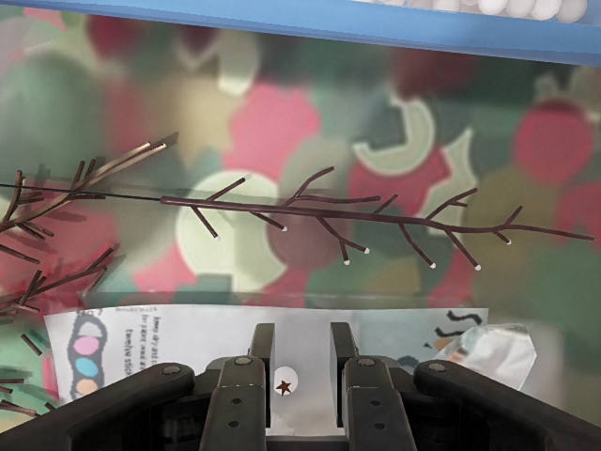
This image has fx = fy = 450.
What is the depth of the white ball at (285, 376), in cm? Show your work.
Physical span ≈ 1.2 cm
Edge pixels: (285, 366), (285, 394)
Apparent span = 394 − 366 = 28 px
Depth = focal length × physical span ÷ apparent span = 450 × 1.2 ÷ 28 = 19.3 cm
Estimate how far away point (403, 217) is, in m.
0.207
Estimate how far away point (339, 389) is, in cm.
13.2
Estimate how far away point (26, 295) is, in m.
0.201
